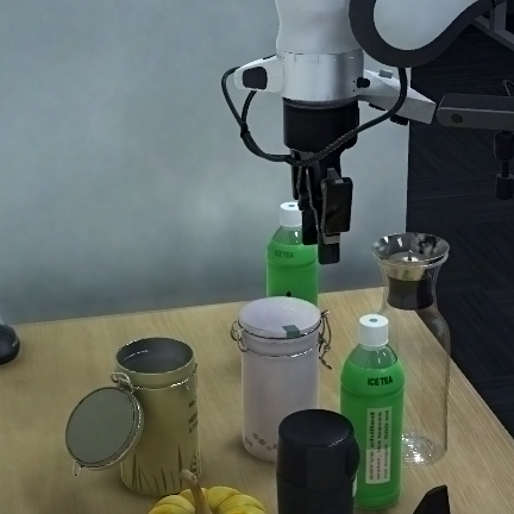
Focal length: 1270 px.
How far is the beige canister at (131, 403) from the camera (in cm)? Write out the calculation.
Actual span ≈ 16.3 cm
Opposite edges: (129, 342), (134, 491)
Span in the image = √((134 − 129)² + (491 − 342)²) = 149 px
Depth = focal length × actual span / span in the image = 1270 × 16.3 / 149 = 138.9 cm
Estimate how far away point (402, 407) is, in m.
1.320
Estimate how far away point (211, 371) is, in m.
1.644
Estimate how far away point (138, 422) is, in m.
1.309
